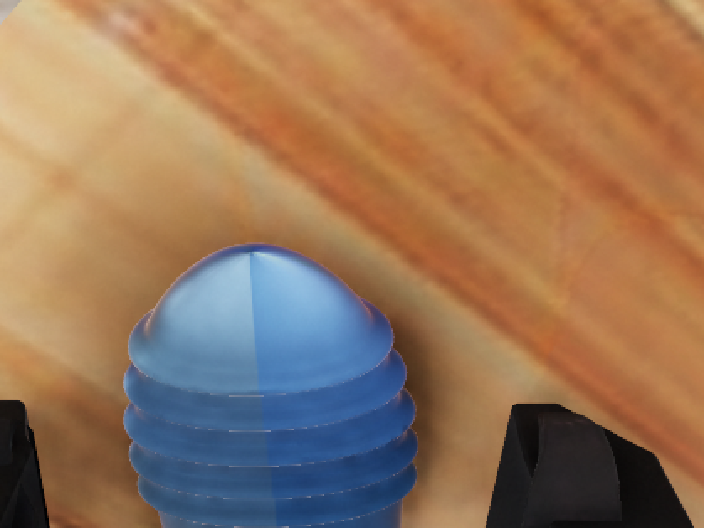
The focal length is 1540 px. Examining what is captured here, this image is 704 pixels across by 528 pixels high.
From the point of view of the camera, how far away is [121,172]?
127 mm

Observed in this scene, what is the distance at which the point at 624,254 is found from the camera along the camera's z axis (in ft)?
0.434

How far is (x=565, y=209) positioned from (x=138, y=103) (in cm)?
3.6

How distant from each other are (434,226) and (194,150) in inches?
0.83

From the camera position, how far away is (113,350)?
139mm

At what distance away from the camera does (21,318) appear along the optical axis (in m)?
0.136

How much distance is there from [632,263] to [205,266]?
0.133 feet

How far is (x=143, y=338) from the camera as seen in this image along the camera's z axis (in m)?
0.118

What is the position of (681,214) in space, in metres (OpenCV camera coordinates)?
(0.028, -0.004, 0.130)

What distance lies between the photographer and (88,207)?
12.9 cm

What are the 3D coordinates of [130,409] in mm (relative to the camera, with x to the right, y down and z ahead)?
(-19, 12, 129)

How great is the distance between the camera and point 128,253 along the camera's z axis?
0.132 metres

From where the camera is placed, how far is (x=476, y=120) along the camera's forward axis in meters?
0.124

